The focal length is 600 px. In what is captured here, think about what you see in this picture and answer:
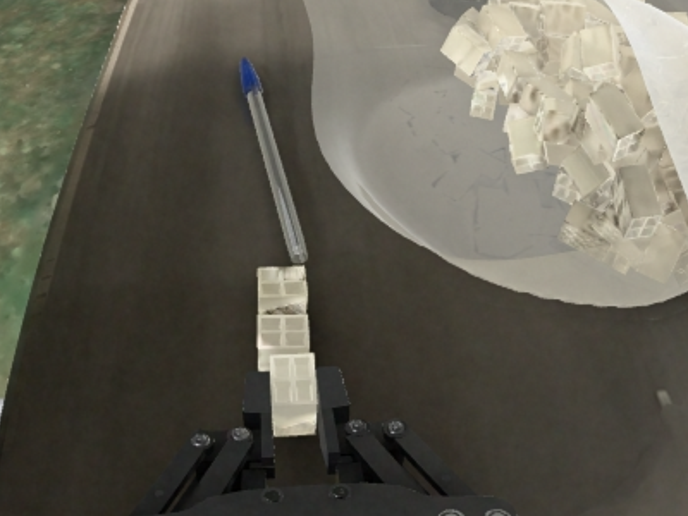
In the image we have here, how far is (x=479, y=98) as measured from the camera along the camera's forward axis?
0.326 m

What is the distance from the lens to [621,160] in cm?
25.7

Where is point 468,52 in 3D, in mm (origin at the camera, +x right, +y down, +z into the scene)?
(70, -110, 308)

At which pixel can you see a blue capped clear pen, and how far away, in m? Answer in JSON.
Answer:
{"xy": [291, 229], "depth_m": 0.254}

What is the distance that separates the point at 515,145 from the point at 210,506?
0.756 feet

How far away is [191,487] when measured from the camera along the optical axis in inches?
5.92

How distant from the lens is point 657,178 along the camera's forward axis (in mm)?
257

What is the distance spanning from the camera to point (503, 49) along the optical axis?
12.11 inches

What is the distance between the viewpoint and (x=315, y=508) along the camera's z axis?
123 millimetres

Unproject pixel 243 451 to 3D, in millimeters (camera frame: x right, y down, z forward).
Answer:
(-24, 49, 144)

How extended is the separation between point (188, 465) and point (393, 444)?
2.08 inches

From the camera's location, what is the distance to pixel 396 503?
12.5cm

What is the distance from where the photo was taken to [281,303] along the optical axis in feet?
0.705
